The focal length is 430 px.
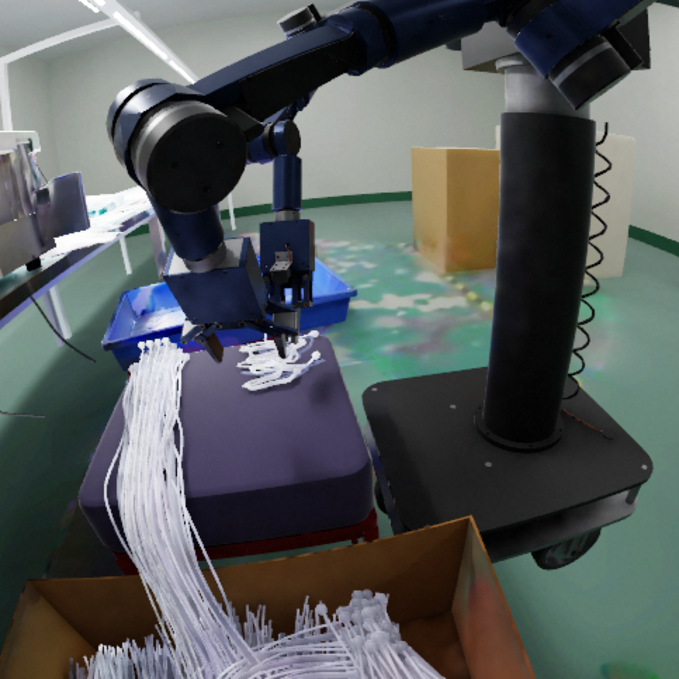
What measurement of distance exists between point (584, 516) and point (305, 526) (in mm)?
549

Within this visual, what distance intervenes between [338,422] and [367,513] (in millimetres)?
135

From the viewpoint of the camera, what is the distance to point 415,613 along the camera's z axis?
63.7 centimetres

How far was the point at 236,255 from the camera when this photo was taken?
38.3 centimetres

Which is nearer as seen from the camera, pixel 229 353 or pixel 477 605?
pixel 477 605

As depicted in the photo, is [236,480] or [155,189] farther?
[236,480]

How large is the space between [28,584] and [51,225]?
672mm

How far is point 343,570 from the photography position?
53.8 cm

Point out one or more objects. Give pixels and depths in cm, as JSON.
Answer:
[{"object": "stool", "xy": [373, 532], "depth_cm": 57.0}]

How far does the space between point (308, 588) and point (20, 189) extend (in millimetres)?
913

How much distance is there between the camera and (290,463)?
53.4cm

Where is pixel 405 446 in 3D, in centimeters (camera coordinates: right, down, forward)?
(12.6, 20.5, 80.9)

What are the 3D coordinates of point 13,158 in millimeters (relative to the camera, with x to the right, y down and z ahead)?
(-665, -376, 659)

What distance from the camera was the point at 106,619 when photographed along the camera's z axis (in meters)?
0.510

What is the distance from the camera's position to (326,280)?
1.201 m

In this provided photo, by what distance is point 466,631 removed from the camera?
0.565m

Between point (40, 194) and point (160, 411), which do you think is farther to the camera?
point (40, 194)

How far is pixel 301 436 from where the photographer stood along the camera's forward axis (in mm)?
582
